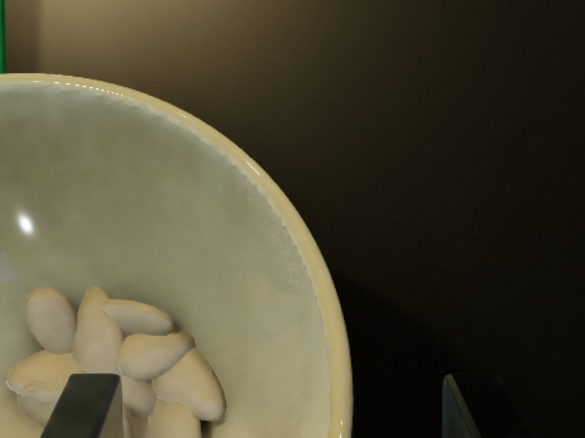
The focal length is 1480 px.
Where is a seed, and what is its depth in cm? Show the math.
Pixel: (195, 371)
Edge pixels: (173, 367), (215, 421)
Size in the image = √((215 - 173)² + (421 - 367)²) = 68 px
Physical size ≈ 1.2 cm
Distance = focal length × physical size / size in the image = 1480 × 1.2 / 68 = 26.1 cm
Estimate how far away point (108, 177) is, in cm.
24.0
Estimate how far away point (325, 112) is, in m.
0.271
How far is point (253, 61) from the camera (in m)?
0.276
